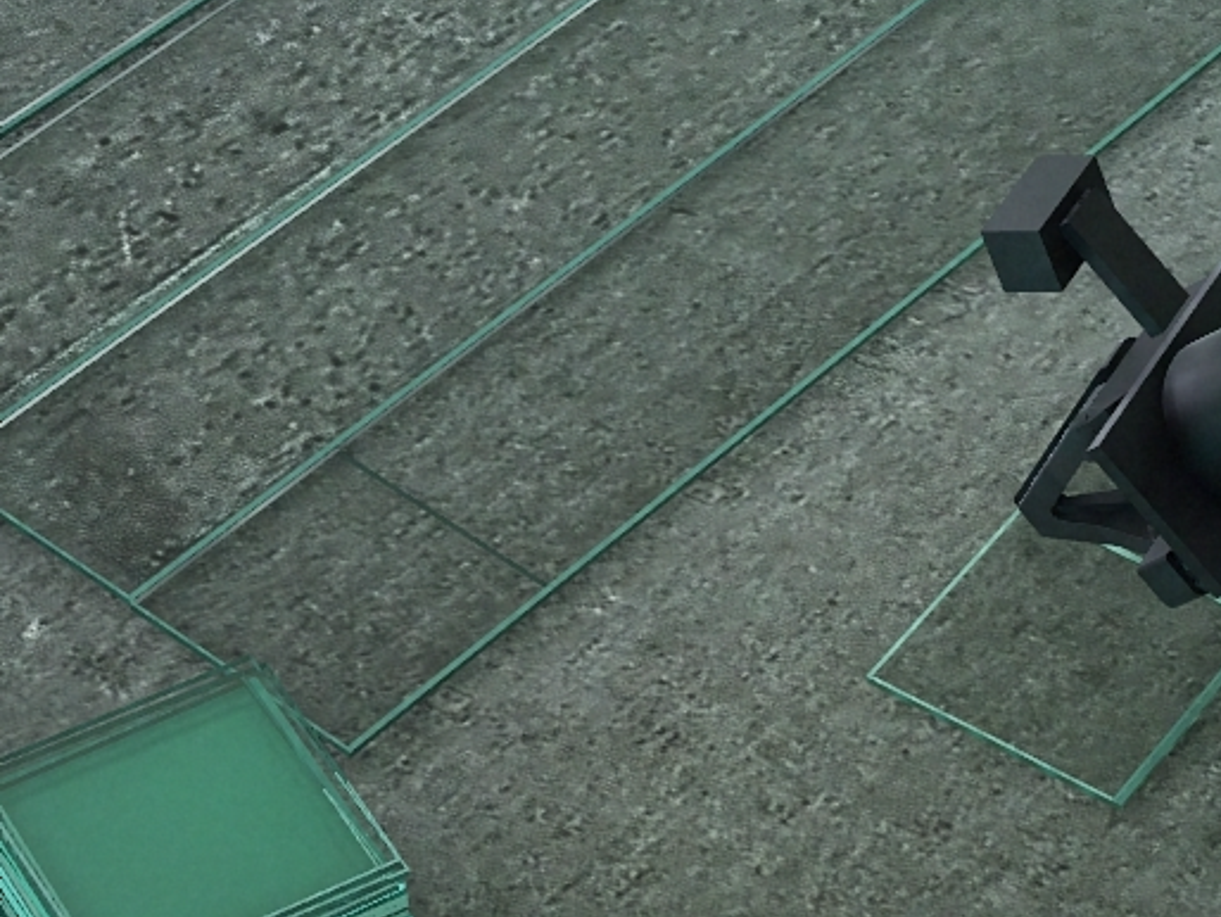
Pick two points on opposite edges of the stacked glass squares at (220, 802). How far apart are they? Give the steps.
Real size ≈ 9.9 cm
Edge pixels: (36, 884), (324, 757)
Apparent size = √((324 − 36)² + (884 − 757)²) = 315 px
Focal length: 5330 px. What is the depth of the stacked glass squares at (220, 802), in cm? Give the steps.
Distance from the camera = focal length × real size ÷ apparent size = 5330 × 9.9 ÷ 315 = 167.5 cm
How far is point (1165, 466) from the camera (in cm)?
170.1
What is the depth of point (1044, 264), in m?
1.690
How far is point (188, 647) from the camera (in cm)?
178.4
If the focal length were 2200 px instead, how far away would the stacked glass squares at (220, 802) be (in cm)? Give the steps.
Distance from the camera = focal length × real size ÷ apparent size = 2200 × 9.9 ÷ 315 = 69.1 cm
